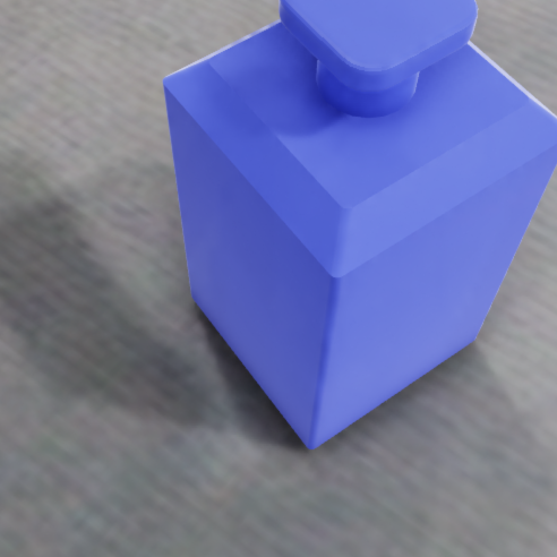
depth of the blue bottle shaped block @ (x=365, y=77)
(Unit: centimeters) Reply in plain English. Answer: 11.4 centimeters or so.
Less than 40 centimeters between the lens and the surface at (x=152, y=99)? Answer: Yes
Who's closer to the camera, the surface at (x=75, y=165) or the surface at (x=486, y=413)? Reply in plain English. Answer: The surface at (x=486, y=413).
dist the blue bottle shaped block @ (x=365, y=77) to the surface at (x=486, y=413) (centimeters)? Reply in plain English. Answer: Approximately 9.6 centimeters.
What's the z-distance of the surface at (x=280, y=39) from the camera (centimeters)? Reply in plain English. Answer: Its depth is about 13.7 centimeters.
Which one is farther, camera-wise: the surface at (x=494, y=332) or the surface at (x=289, y=11)? Reply in plain English. Answer: The surface at (x=494, y=332) is more distant.
